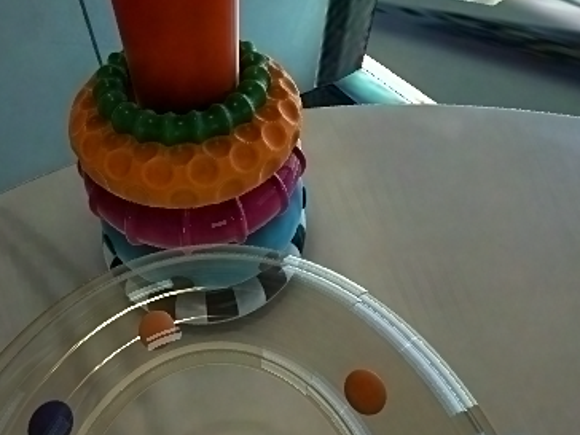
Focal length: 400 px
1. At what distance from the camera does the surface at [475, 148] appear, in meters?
0.282 meters
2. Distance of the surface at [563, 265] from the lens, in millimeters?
237 millimeters
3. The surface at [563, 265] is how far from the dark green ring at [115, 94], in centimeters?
23.2 centimeters
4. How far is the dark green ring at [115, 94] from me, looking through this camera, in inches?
4.8 inches
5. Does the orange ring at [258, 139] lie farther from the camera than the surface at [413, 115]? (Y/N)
N
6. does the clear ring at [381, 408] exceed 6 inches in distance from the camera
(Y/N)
N
